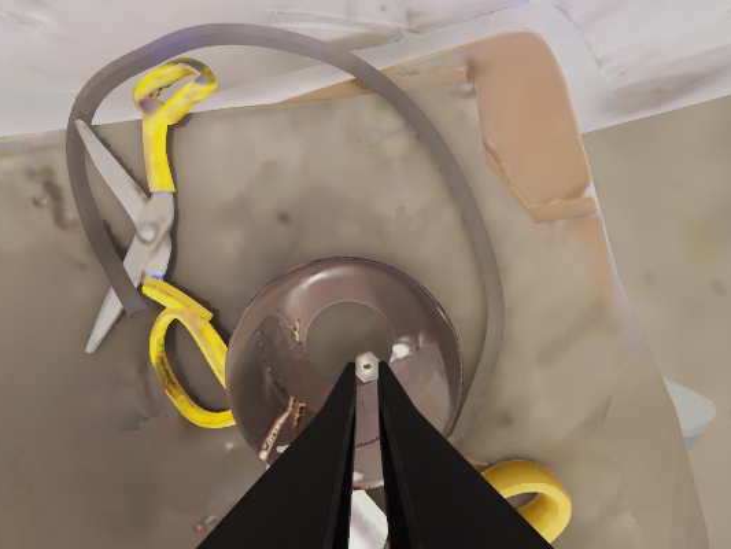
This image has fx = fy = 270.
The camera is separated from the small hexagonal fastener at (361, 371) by 0.10 m.
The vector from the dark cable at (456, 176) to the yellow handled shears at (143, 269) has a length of 0.18 m.
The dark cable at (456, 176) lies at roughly 0.15 m from the camera.
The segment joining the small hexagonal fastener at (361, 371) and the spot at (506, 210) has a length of 0.13 m.
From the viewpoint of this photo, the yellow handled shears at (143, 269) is 0.15 m away.
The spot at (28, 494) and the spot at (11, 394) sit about 0.06 m from each other.
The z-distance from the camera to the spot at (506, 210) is 0.16 m.
